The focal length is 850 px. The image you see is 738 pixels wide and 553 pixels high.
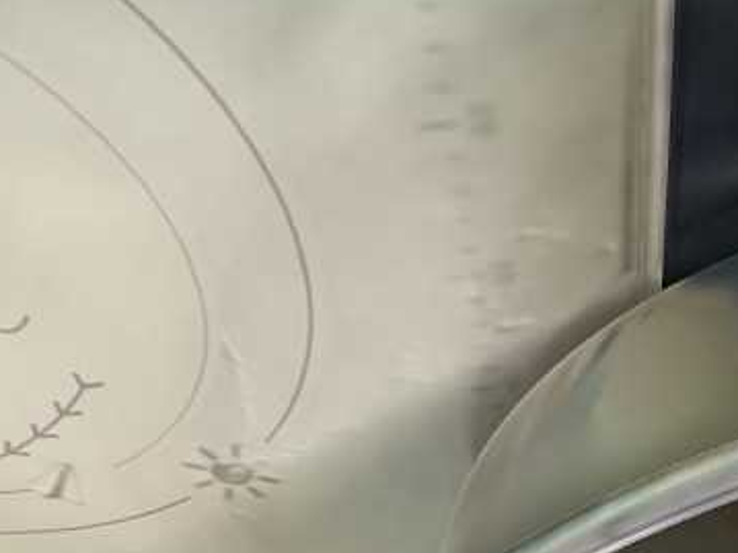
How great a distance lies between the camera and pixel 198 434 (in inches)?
11.55

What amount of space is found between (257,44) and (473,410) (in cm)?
13.9

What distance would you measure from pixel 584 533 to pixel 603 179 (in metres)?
0.100

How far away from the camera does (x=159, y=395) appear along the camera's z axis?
280 mm

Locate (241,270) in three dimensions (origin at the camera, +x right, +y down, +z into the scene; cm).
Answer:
(-3.5, -0.1, 24.1)

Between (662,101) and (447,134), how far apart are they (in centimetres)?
5.1

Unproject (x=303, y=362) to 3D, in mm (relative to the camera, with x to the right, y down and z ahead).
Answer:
(-20, 27, 266)

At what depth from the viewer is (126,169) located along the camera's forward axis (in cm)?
22.1

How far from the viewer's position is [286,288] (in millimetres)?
245

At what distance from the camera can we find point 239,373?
0.888 ft

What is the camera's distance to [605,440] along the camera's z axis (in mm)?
175

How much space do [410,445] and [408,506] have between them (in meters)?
0.039

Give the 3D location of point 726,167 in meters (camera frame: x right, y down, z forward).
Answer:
(0.091, -0.028, 0.212)

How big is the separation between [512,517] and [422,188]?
85 millimetres

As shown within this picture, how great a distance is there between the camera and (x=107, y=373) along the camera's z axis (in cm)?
27.4

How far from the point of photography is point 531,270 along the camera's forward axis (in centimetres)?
23.5

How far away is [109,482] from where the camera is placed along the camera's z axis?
1.033ft
